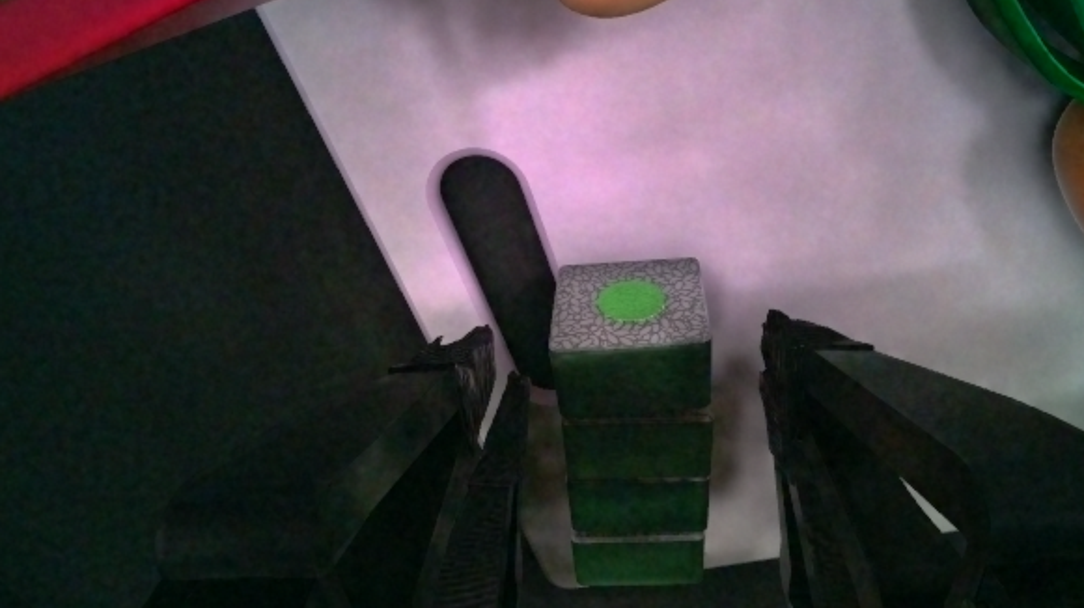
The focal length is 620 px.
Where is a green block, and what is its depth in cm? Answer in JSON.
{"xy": [646, 508], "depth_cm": 16.5}
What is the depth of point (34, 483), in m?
0.23
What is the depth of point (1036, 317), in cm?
17.6
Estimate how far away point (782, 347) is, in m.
0.13
